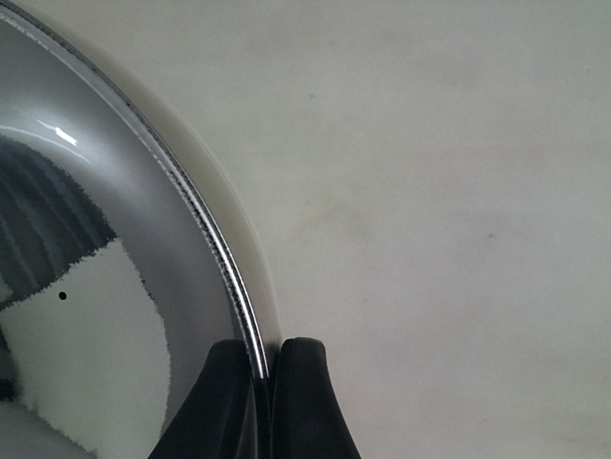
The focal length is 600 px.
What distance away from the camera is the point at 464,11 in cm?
15.8

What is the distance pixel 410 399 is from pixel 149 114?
0.467 feet

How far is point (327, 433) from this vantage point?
7.1 centimetres

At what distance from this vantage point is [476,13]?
0.516 ft

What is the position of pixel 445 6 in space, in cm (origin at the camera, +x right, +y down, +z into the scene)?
(3.7, -5.9, 15.9)

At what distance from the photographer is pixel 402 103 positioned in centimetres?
16.8

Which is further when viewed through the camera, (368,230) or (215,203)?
(368,230)

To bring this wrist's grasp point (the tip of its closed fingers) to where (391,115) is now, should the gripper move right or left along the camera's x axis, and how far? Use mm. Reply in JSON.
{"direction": "right", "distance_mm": 31}

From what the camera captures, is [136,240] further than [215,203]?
Yes

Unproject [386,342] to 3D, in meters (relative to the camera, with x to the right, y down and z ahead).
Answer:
(0.025, 0.036, 0.188)

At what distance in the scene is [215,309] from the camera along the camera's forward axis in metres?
0.130

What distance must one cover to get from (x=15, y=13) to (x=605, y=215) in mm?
150

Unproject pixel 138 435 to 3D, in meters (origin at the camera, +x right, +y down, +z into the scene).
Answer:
(-0.040, 0.050, 0.145)

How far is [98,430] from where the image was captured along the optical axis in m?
0.149

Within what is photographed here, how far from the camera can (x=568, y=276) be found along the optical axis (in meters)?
0.170

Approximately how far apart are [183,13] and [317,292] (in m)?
0.093

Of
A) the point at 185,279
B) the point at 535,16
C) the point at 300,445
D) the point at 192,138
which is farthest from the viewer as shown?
the point at 535,16

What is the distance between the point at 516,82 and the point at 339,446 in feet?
0.403

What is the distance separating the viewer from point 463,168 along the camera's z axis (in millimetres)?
169

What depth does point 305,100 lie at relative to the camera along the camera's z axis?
0.569ft

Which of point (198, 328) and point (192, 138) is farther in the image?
point (198, 328)

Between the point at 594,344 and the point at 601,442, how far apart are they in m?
0.033

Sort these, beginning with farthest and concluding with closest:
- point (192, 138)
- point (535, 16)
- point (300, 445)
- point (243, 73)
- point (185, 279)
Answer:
point (243, 73)
point (535, 16)
point (185, 279)
point (192, 138)
point (300, 445)

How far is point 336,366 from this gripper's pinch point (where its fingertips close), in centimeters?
9.6

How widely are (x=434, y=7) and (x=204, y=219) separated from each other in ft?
0.360

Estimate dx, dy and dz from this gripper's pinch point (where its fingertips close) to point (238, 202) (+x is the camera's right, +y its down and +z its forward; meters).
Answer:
(-0.005, -0.028, -0.003)

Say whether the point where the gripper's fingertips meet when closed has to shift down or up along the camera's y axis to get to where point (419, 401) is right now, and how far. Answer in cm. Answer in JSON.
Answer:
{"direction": "down", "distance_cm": 3.2}
